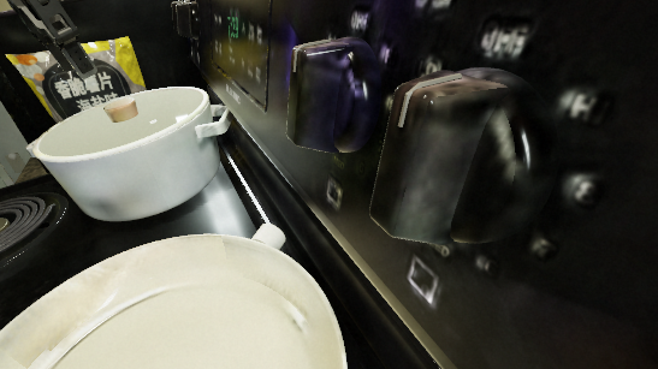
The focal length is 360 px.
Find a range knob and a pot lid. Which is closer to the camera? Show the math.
Range knob: at (321, 87), depth: about 15.1 cm
Pot lid: at (129, 129), depth: about 47.5 cm
Comparison: 15.1 < 47.5
Closer to the camera: range knob
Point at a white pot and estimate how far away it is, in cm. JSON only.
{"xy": [140, 196], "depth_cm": 46.4}
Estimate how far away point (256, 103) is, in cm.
30.3
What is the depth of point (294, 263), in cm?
30.0
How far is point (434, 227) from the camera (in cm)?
10.3
